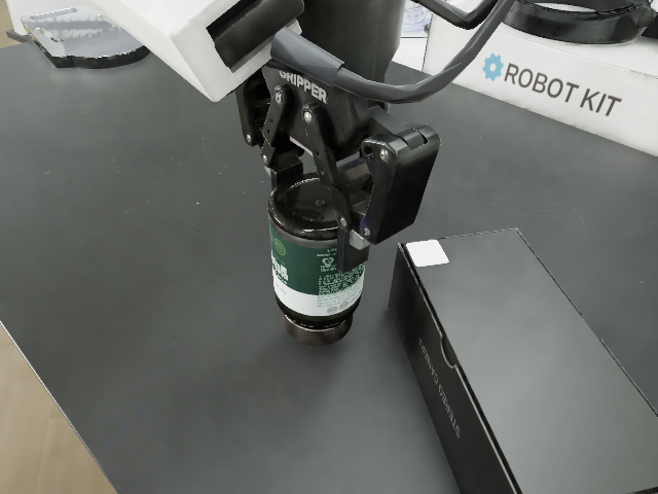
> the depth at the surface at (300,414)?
33.7 cm
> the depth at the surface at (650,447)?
24.7 cm
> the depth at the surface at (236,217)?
49.6 cm
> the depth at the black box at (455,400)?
28.7 cm
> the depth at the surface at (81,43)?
78.7 cm
